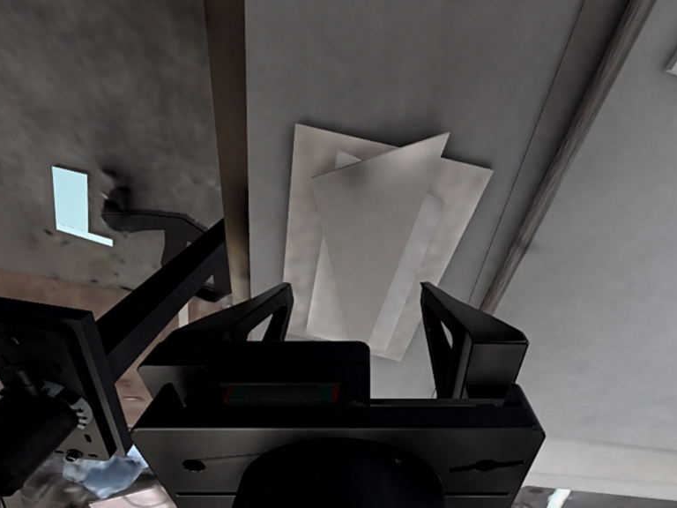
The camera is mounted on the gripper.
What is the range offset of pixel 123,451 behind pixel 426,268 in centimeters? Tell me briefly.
Estimated 15.5 cm.

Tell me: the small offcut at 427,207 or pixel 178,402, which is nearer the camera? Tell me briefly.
Looks like pixel 178,402.

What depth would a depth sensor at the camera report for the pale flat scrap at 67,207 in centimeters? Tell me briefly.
Close to 130.8 cm.

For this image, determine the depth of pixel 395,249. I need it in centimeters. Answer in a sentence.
It's roughly 19.5 cm from the lens.

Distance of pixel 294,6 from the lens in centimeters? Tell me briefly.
Depth: 15.0 cm.

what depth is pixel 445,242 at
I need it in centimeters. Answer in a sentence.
The depth is 19.7 cm.

